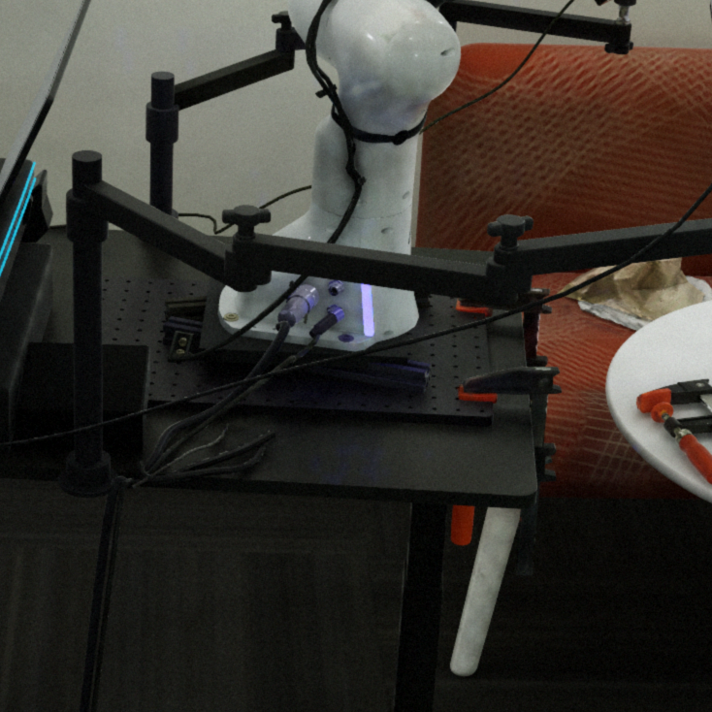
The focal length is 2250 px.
Need the closer of pixel [46, 408] and pixel [103, 500] to the camera. Answer in a sentence. Between pixel [46, 408] and pixel [103, 500], the one more in the foreground is pixel [46, 408].
Which of these is closer to the viewer: the cord at [116, 535] or pixel [471, 144]? Answer in a sentence. Between pixel [471, 144] and the cord at [116, 535], the nearer to the camera turns out to be the cord at [116, 535].
how much farther is pixel [101, 444] compared to pixel [554, 249]
Answer in a sentence. With pixel [554, 249] set to zero depth, pixel [101, 444] sits at 0.33 meters.
What distance separates pixel [48, 322] from the camera? Answer in a sentence. Pixel [48, 322] sits 2.56 meters from the camera.
Determine the distance from the cord at [116, 535] to pixel [103, 500]. Answer in a sentence. The vector from the cord at [116, 535] to pixel [103, 500] has a length of 1.52 meters.
For this image, determine the depth of pixel [71, 551]. Answer in a sentence. Measured from the camera, pixel [71, 551] is 3.60 meters away.
For the log: distance between pixel [554, 249] and pixel [101, 444]? Answer in a sentence. The estimated distance from pixel [101, 444] to pixel [554, 249] is 0.56 meters.
